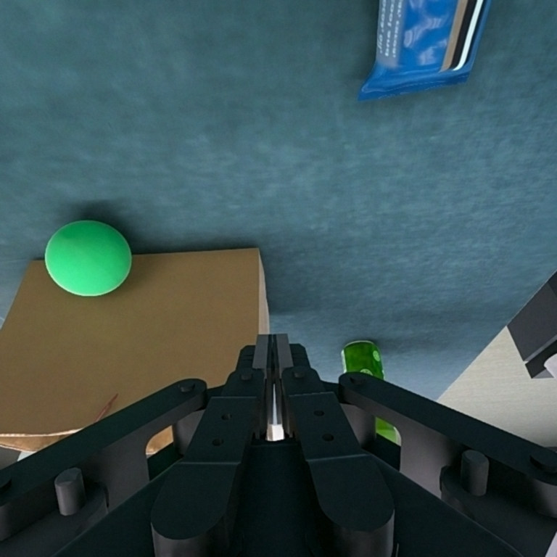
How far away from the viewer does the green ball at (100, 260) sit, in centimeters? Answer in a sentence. The range from the camera to the green ball at (100, 260) is 26.4 centimeters.
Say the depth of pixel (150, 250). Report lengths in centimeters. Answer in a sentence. Relative to the camera, pixel (150, 250) sits at a depth of 32.9 centimeters.
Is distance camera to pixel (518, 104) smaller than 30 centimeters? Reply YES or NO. YES
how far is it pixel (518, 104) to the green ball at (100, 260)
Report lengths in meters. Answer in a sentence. As the crow flies, pixel (518, 104) to the green ball at (100, 260) is 0.312 meters.
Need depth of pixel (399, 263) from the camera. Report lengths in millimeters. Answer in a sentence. Seen from the camera, pixel (399, 263) lies at a depth of 354 millimeters.
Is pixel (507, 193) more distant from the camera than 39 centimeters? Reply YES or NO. NO
